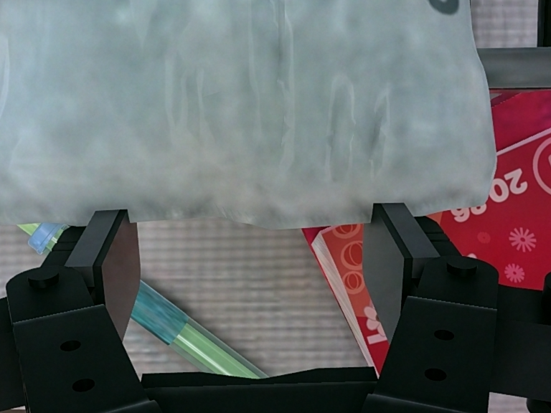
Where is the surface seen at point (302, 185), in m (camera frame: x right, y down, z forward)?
(0.006, -0.004, 0.145)

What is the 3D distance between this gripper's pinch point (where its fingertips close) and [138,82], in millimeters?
44

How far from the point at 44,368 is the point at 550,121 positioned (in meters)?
0.459

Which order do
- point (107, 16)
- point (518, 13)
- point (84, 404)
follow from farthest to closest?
1. point (518, 13)
2. point (107, 16)
3. point (84, 404)

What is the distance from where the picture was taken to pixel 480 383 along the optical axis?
0.253 feet

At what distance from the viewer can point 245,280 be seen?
0.522 metres

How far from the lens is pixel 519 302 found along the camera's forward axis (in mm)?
115

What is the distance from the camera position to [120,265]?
13.7 centimetres

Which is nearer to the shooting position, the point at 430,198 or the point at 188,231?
the point at 430,198

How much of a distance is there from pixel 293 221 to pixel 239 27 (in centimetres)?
4.3

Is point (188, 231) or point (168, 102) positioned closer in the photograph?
point (168, 102)

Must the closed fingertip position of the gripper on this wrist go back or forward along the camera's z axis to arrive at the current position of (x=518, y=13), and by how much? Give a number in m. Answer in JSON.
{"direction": "forward", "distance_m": 0.343}

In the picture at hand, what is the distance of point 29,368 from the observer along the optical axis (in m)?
0.080

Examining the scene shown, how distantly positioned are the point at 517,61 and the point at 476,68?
26 millimetres

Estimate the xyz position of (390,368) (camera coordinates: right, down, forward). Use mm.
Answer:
(13, 19, 80)

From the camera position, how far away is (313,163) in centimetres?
14.4

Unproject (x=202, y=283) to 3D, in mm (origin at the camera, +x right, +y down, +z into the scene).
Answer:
(-55, 59, 522)

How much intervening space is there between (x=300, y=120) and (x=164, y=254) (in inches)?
15.38

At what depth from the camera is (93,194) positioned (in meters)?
0.143

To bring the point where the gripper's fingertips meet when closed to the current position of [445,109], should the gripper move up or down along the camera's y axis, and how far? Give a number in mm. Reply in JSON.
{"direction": "up", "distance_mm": 28}

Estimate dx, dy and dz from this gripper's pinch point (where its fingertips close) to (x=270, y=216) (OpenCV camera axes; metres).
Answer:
(0.004, -0.006, -0.008)

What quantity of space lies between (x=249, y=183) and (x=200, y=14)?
0.035 metres

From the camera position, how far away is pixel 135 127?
0.140 metres

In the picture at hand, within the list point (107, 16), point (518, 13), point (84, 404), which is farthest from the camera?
point (518, 13)

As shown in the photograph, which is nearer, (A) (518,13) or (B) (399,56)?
(B) (399,56)

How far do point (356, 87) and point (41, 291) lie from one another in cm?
7.3

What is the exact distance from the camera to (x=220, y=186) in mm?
144
